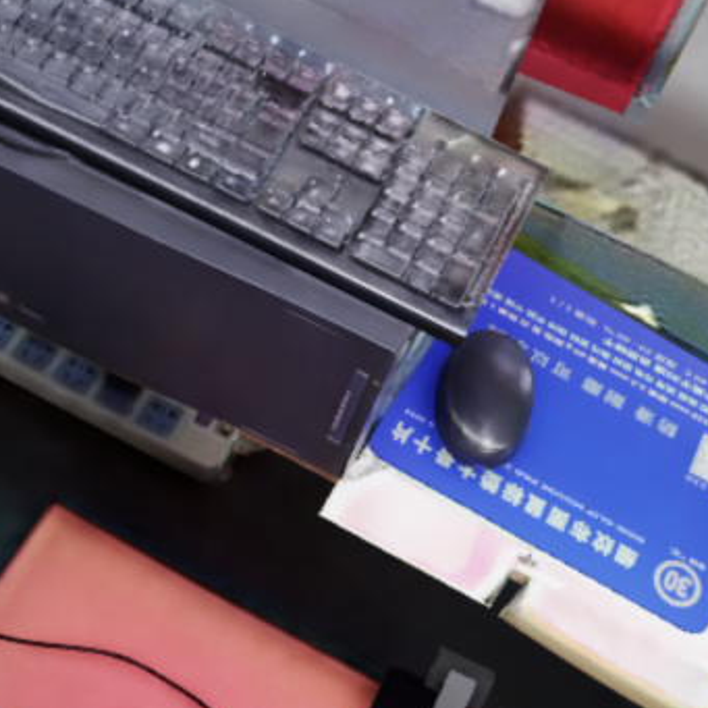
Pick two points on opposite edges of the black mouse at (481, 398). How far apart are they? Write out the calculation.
True size ≈ 6.7 cm
Opposite edges: (436, 391), (533, 407)
Size in pixels = √((533 - 436)² + (407 - 391)²) = 98 px
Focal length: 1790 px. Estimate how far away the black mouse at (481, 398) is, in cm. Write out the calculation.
Distance from the camera = focal length × true size / size in pixels = 1790 × 6.7 / 98 = 122.4 cm
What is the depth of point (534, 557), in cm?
118.4
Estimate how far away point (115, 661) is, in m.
1.45
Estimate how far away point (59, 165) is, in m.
1.07
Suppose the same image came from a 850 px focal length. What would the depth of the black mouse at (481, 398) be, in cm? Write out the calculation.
Distance from the camera = focal length × true size / size in pixels = 850 × 6.7 / 98 = 58.1 cm
